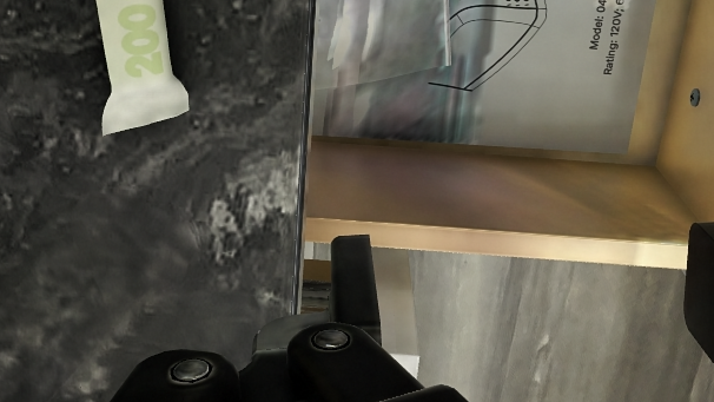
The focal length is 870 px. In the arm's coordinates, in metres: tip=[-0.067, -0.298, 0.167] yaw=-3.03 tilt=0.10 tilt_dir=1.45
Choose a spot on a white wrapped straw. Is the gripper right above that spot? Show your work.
White wrapped straw: at (141, 32)
Spot straight below the gripper: (431, 3)
Offset right in the picture ~ -0.088 m
Offset up in the picture ~ 0.031 m (measured in the arm's xy plane; from this camera angle, the point appears below the landing spot)
Picture right, in the arm's axes = (cos(yaw), sin(yaw)) = (cos(-3.03), sin(-3.03)) = (-0.994, -0.111)
Picture up, in the arm's axes = (-sin(yaw), cos(yaw)) = (0.111, -0.994)
Move = offset right * picture right + offset up * picture up = -0.088 * (-0.994, -0.111) + 0.031 * (0.111, -0.994) = (0.091, -0.021) m
Target = tip + move = (-0.067, -0.298) + (0.091, -0.021) = (0.024, -0.319) m
Length of the move = sqrt(0.091**2 + (-0.021)**2) = 0.093 m
Lined up (within 0.02 m)? 0.093 >= 0.02, so no
